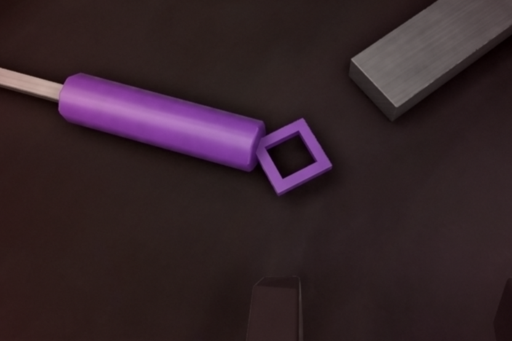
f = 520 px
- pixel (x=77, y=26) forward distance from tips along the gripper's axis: 5.0 in
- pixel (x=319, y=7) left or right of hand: left
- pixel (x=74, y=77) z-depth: 6.8 in
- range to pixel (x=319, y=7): 8.0 in
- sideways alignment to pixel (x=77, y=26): left by 4.1 in
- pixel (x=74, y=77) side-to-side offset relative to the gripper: left by 3.7 in
